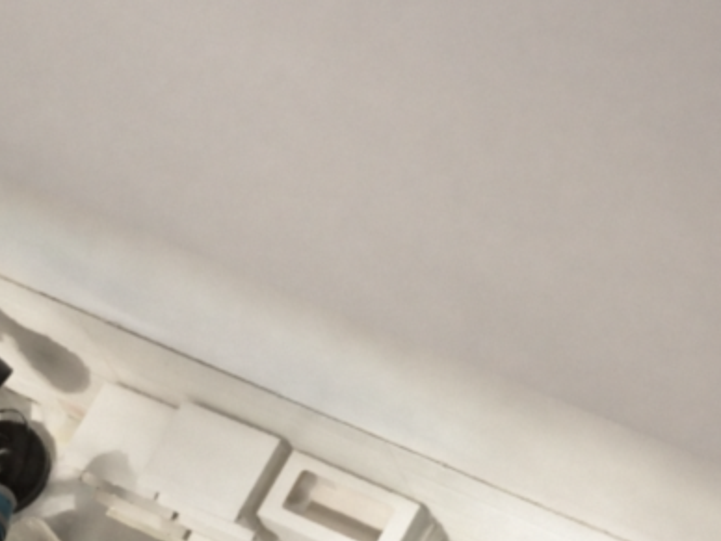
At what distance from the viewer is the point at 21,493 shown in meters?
4.270

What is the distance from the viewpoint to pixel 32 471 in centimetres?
428.4

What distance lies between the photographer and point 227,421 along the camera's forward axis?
3.872 meters

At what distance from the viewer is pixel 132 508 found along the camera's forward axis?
13.400 ft

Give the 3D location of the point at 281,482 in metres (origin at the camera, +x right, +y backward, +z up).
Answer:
(-0.109, -3.836, -0.292)

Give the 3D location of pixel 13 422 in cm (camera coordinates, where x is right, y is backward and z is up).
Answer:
(-53.7, -433.4, -23.7)

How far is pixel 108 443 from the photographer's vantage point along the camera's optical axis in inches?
156.81

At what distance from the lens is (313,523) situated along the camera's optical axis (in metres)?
3.796

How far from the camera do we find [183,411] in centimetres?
389.8

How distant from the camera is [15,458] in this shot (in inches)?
169.24

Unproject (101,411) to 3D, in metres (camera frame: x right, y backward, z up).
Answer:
(-0.372, -4.009, -0.203)

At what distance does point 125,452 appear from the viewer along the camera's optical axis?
3970 millimetres
